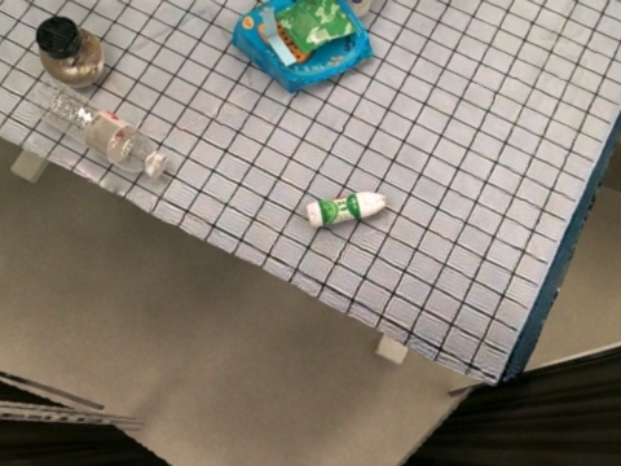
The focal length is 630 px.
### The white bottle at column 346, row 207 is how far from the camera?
About 91.8 cm from the camera.

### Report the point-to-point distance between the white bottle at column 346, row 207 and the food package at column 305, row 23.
Looks like 30.3 cm.

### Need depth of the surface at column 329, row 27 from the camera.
That's 98.0 cm.

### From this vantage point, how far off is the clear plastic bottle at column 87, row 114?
Maybe 92.7 cm.

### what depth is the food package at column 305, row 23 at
Roughly 98.1 cm from the viewpoint.

